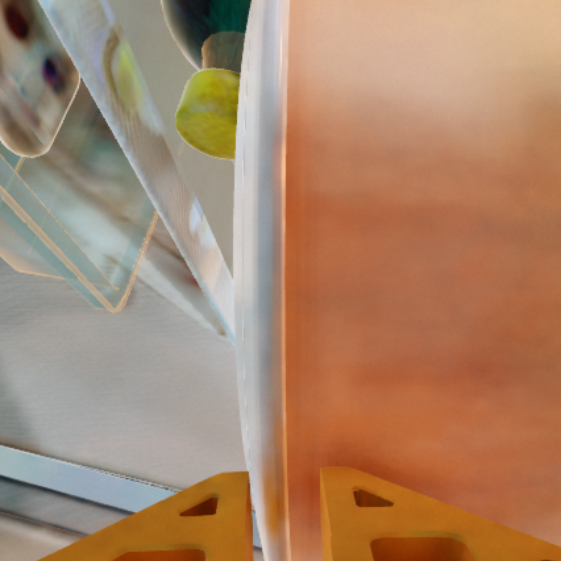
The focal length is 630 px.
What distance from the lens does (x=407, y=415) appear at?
0.092 m

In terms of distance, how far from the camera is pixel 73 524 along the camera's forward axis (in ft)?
1.419

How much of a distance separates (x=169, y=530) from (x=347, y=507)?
22 mm

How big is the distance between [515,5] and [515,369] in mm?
56

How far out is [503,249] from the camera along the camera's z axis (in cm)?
8.8

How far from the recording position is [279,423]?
8.7 centimetres

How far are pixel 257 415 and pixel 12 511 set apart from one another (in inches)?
16.64

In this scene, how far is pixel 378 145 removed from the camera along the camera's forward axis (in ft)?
0.289

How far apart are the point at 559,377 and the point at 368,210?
0.037 meters

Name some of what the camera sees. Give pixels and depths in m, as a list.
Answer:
- plate [252, 299]: 0.087 m

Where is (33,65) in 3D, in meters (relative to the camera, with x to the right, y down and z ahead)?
(-0.168, -0.147, 0.418)

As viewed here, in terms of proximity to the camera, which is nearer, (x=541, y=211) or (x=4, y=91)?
(x=541, y=211)

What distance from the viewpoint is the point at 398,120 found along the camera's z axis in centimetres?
8.9

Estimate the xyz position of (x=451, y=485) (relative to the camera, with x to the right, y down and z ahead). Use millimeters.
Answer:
(26, 31, 97)

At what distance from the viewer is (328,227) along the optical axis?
87 mm

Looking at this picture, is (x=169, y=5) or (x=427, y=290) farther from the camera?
(x=169, y=5)

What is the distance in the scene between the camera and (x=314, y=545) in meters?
0.105

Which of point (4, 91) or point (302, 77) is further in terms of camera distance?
point (4, 91)
